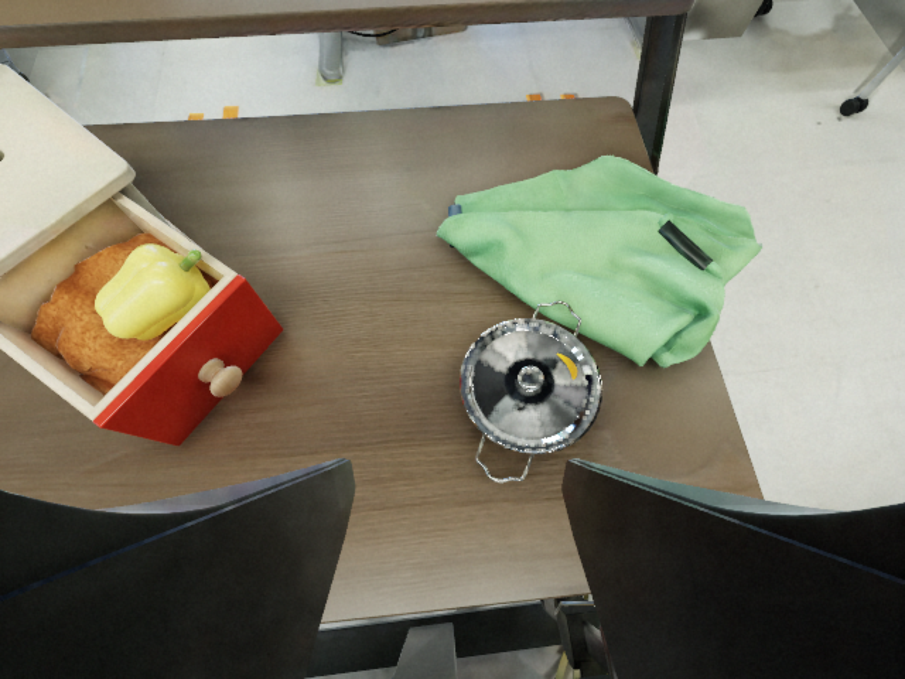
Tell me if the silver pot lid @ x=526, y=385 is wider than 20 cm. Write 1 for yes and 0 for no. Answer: 0
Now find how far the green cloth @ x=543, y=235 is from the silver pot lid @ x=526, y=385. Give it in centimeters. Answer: 14.8 cm
